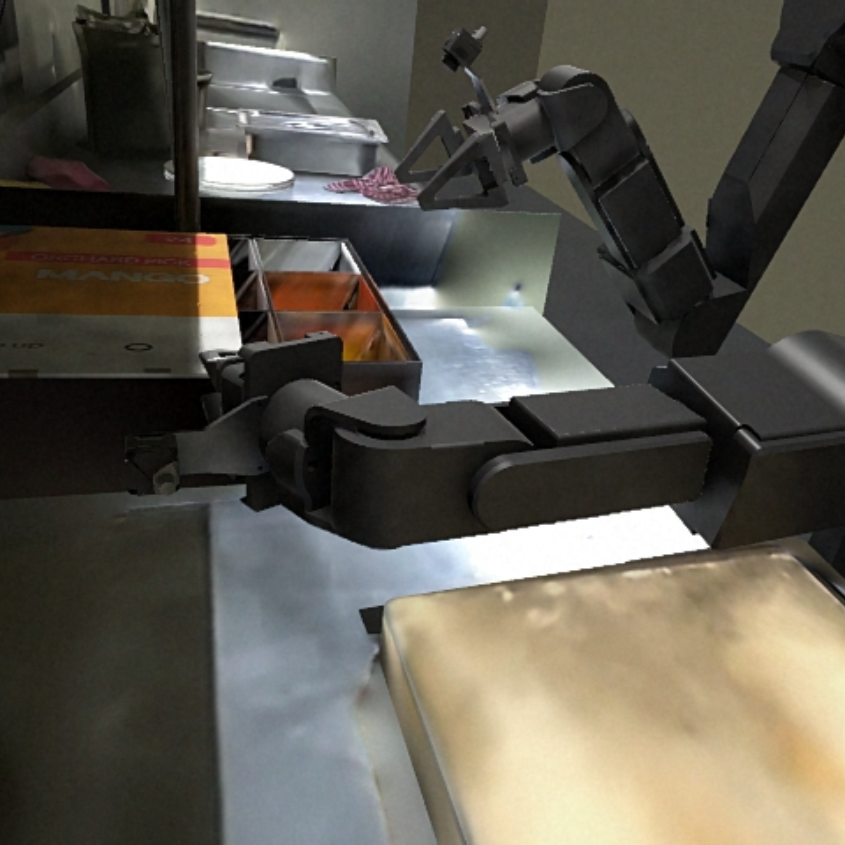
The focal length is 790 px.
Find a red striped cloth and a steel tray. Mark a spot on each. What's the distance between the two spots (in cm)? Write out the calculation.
Red striped cloth: at (388, 183), depth ≈ 161.5 cm
Steel tray: at (342, 155), depth ≈ 169.5 cm
Offset across the image ≈ 13.6 cm
Depth offset = 169.5 - 161.5 = 8.0 cm
Distance = √(offset across the image² + depth offset²) = √(13.6² + 8.0²) = 15.8 cm
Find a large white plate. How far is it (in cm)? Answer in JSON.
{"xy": [261, 178], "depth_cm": 148.5}
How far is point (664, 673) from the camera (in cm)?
44.5
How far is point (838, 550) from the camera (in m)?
0.98
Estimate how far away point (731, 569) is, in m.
0.54
